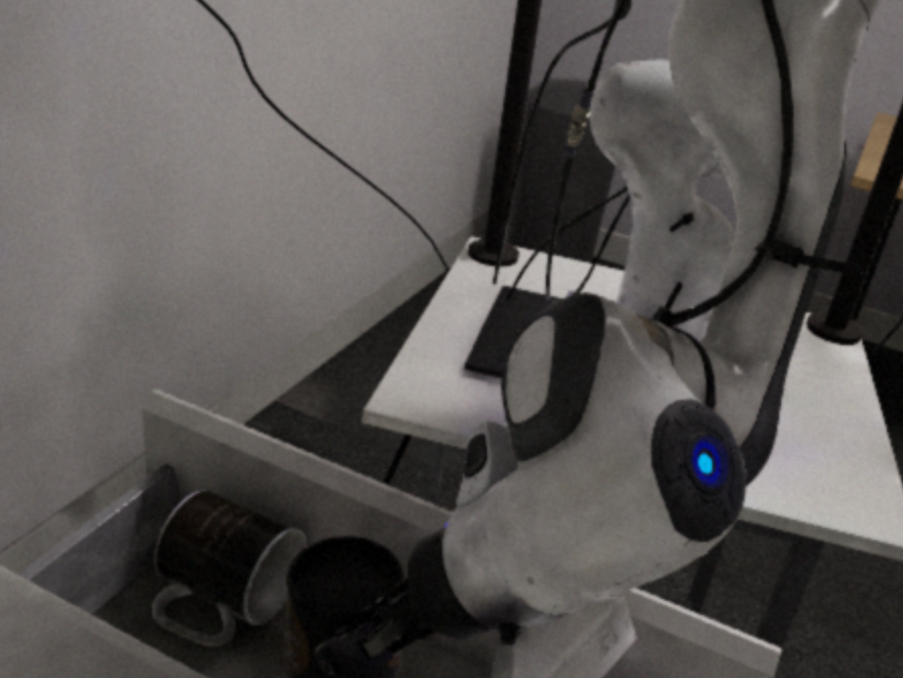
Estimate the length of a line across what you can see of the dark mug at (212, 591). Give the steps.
Physical size ≈ 11.7 cm
Edges: (192, 639), (248, 507)
Size in pixels = √((248 - 192)² + (639 - 507)²) = 143 px
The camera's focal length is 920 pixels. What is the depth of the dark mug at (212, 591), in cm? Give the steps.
Depth = focal length × physical size / size in pixels = 920 × 11.7 / 143 = 75.3 cm
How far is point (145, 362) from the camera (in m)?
1.813
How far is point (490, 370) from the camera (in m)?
1.115
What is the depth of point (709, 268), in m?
0.986
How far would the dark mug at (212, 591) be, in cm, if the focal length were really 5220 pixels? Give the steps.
Depth = focal length × physical size / size in pixels = 5220 × 11.7 / 143 = 427.1 cm
